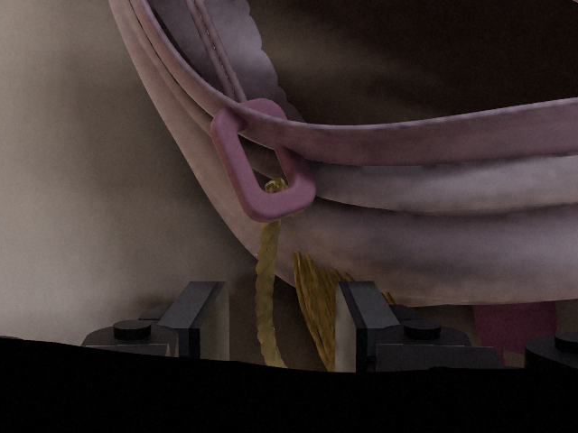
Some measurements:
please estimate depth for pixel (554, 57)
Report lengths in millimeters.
Approx. 225 millimeters
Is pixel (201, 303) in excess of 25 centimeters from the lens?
No
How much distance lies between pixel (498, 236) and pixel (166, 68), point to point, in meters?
Approx. 0.068 meters
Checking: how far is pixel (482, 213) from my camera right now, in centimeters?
Approx. 14.4 centimeters
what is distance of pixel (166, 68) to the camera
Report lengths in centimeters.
Approx. 13.5 centimeters
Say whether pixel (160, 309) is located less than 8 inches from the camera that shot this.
Yes
